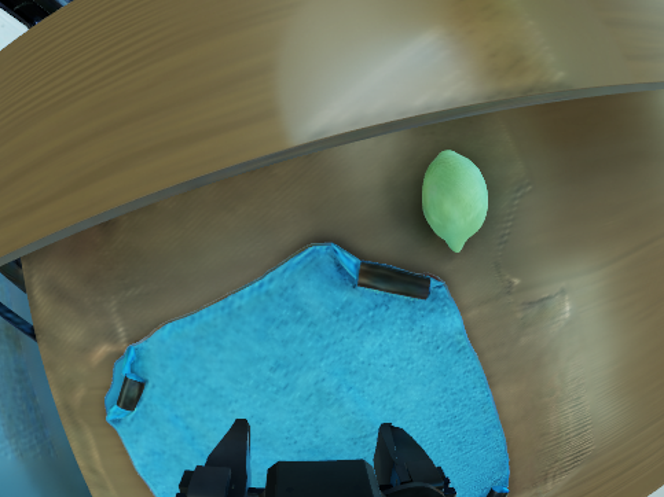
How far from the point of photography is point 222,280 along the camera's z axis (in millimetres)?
256

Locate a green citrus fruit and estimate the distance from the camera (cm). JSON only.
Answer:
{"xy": [468, 197], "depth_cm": 21.1}

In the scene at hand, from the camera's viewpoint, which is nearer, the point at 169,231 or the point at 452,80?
the point at 452,80

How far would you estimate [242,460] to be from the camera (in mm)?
118

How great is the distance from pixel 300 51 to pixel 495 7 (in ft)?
0.299

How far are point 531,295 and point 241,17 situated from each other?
25.7cm

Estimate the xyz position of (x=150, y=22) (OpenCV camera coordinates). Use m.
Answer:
(-0.080, -0.105, 0.135)

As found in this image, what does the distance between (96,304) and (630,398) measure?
0.474 meters

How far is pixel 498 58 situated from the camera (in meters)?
0.131

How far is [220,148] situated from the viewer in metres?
0.132

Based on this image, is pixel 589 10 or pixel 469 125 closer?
pixel 589 10

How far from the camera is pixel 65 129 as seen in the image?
0.134m

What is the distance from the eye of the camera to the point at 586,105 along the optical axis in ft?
0.838

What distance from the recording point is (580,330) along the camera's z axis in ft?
0.819

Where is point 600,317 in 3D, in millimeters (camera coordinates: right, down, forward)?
(222, 54, 249)

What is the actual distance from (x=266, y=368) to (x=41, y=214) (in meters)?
0.178

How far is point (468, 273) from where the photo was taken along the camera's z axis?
253 millimetres
